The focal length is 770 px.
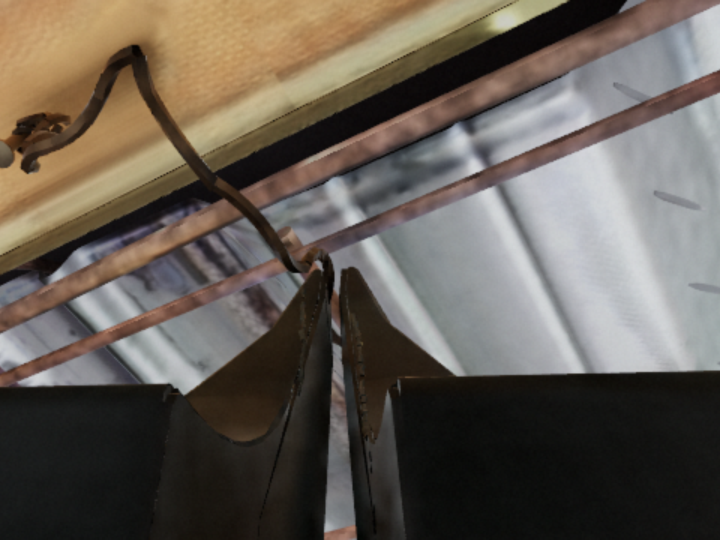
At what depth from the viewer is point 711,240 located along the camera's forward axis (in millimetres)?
314

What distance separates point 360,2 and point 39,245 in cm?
9.5

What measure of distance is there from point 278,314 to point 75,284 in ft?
0.327

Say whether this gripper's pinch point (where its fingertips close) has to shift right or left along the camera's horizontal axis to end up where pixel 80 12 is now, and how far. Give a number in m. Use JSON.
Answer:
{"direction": "left", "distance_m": 0.048}

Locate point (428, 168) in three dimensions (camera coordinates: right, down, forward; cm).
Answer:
(2.3, -3.4, 26.3)

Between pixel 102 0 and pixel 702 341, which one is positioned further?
pixel 702 341

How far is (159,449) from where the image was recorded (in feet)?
0.116

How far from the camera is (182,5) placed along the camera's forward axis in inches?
5.59

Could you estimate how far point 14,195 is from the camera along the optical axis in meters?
0.170

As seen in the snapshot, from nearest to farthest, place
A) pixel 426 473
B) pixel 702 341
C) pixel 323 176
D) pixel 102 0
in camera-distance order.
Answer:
pixel 426 473 < pixel 102 0 < pixel 323 176 < pixel 702 341

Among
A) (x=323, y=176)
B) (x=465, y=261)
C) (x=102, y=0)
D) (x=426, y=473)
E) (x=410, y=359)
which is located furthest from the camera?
(x=465, y=261)

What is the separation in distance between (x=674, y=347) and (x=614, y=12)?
15.7 cm

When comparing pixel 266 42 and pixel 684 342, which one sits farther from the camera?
pixel 684 342

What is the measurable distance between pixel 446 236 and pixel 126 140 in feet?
0.475

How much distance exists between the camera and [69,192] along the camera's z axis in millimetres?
168

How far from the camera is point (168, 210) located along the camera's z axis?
0.334 meters

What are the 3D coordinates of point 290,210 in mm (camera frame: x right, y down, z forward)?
(-25, -21, 280)

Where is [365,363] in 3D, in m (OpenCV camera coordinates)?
(0.001, 0.011, 0.095)

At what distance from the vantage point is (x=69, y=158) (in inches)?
6.42

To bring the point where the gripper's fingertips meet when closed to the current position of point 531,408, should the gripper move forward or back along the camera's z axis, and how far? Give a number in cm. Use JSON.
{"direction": "back", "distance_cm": 11.1}

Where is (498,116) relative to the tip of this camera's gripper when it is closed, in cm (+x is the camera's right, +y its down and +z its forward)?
(4.9, -4.8, 10.4)

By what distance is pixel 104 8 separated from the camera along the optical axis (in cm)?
14.3

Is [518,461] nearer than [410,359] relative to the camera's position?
Yes

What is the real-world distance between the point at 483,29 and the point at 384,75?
20mm

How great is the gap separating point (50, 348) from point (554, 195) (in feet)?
0.884

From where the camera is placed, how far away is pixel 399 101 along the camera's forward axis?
0.394 metres

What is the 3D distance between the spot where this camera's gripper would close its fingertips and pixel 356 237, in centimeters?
10.5
